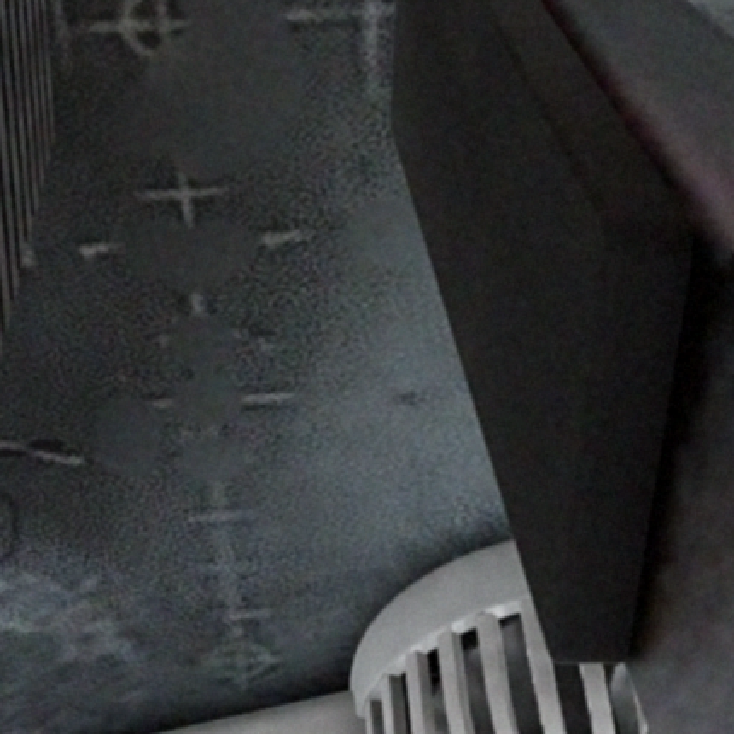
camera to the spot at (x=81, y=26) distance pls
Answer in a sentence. The camera is separated from the spot at (x=81, y=26) by 140mm.
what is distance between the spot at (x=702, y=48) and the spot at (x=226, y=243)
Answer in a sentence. Going straight from the spot at (x=702, y=48) to the spot at (x=226, y=243) covers 96mm.
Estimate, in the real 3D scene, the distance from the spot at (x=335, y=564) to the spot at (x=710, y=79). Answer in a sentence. The distance of the spot at (x=335, y=564) from the spot at (x=710, y=79) is about 138mm.
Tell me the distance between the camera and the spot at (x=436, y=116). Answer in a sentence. The depth of the spot at (x=436, y=116) is 92mm.
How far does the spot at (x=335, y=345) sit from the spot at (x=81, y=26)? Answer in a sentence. The spot at (x=81, y=26) and the spot at (x=335, y=345) are 49mm apart.
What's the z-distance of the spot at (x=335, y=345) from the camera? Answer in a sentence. The z-distance from the camera to the spot at (x=335, y=345) is 170mm.
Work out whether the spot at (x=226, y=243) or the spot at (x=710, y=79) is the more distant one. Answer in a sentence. From the camera's viewpoint, the farther of the spot at (x=226, y=243) and the spot at (x=710, y=79) is the spot at (x=226, y=243).
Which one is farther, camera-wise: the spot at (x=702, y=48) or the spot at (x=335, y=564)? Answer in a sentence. Between the spot at (x=702, y=48) and the spot at (x=335, y=564), the greater distance from the camera belongs to the spot at (x=335, y=564).
